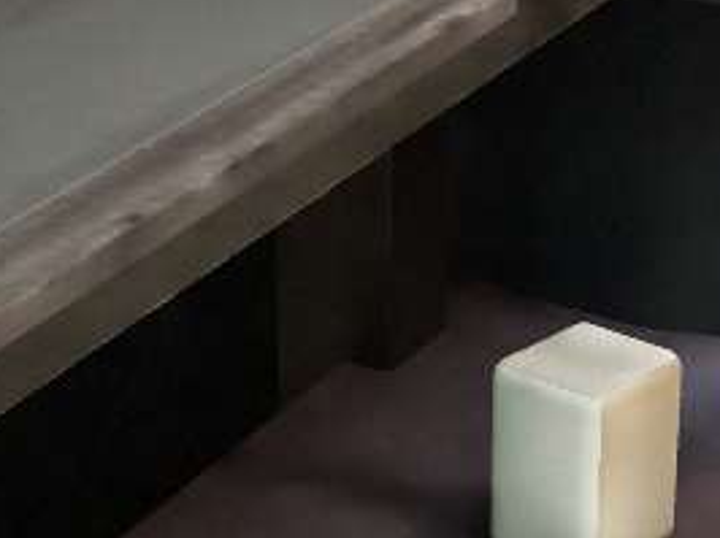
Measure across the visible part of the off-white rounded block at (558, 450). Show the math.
True size ~ 6.1 cm
Endpoints: (493, 447), (676, 456)
Apparent size = sqrt((676 - 493)**2 + (456 - 447)**2) = 183 px
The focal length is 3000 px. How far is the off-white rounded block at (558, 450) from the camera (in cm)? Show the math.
Depth = focal length * true size / apparent size = 3000 * 6.1 / 183 = 100.0 cm
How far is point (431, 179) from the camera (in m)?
1.128
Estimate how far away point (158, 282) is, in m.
0.736
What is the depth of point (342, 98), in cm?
81.0
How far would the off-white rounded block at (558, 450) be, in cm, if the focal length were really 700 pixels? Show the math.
Depth = focal length * true size / apparent size = 700 * 6.1 / 183 = 23.3 cm
